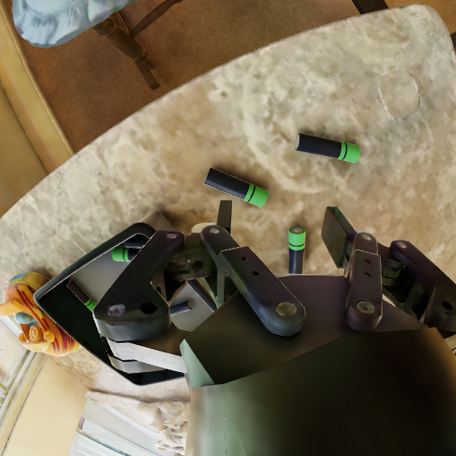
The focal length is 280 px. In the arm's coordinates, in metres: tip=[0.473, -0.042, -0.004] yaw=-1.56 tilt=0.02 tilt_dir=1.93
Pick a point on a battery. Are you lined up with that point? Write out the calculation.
Battery: at (235, 187)
Where the gripper would land: (269, 184)
Gap right in the image ≈ -0.027 m
Gap up in the image ≈ 0.001 m
Image right, in the arm's axes = (cos(yaw), sin(yaw)) = (cos(-1.56), sin(-1.56)) = (0.011, -1.000)
Image up, in the arm's axes = (-sin(yaw), cos(yaw)) = (1.000, 0.011)
Move = gap right · image right + gap up · image up = -0.027 · (0.011, -1.000) + 0.001 · (1.000, 0.011) = (0.001, 0.027) m
Goal = tip + move = (0.473, -0.042) + (0.001, 0.027) = (0.474, -0.015) m
Length of the move = √(0.001² + 0.027²) = 0.027 m
Lined up (within 0.02 m)? 0.027 ≥ 0.02, so no
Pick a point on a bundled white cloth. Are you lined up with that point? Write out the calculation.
Bundled white cloth: at (174, 430)
Where the gripper would land: (269, 184)
Gap right in the image ≈ -0.103 m
Gap up in the image ≈ -0.385 m
Image right, in the arm's axes = (cos(yaw), sin(yaw)) = (cos(-1.56), sin(-1.56)) = (0.011, -1.000)
Image up, in the arm's axes = (-sin(yaw), cos(yaw)) = (1.000, 0.011)
Move = gap right · image right + gap up · image up = -0.103 · (0.011, -1.000) + (-0.385) · (1.000, 0.011) = (-0.386, 0.099) m
Goal = tip + move = (0.473, -0.042) + (-0.386, 0.099) = (0.087, 0.057) m
Length of the move = √((-0.386)² + 0.099²) = 0.398 m
Lined up (within 0.02 m)? 0.398 ≥ 0.02, so no
